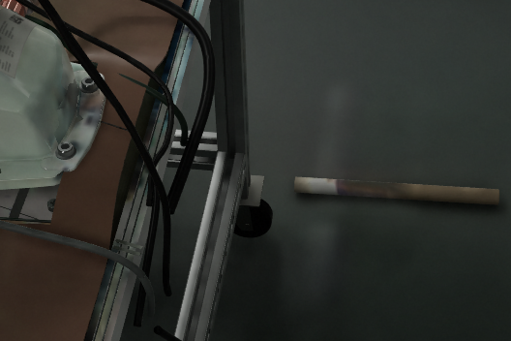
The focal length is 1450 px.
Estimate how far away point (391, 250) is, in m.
2.115
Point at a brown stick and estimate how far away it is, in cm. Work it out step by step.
Position in the image: (474, 194)
Edge pixels: (294, 184), (499, 197)
Apparent size = √((499 - 294)² + (197 - 184)²) = 205 px
Physical size ≈ 30.8 cm
Depth = focal length · physical size / apparent size = 1450 · 30.8 / 205 = 217.9 cm
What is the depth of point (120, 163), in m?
1.145
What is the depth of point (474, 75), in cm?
241.7
